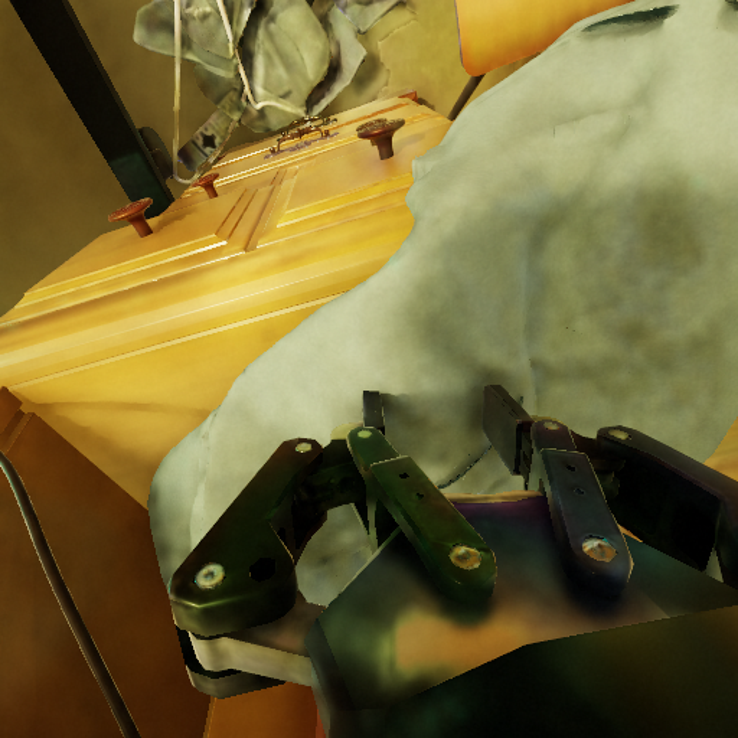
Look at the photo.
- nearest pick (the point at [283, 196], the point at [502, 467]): the point at [502, 467]
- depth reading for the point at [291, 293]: 20.3 centimetres
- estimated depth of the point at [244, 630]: 7.4 centimetres
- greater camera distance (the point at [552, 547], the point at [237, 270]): the point at [237, 270]
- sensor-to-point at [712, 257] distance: 16.9 centimetres
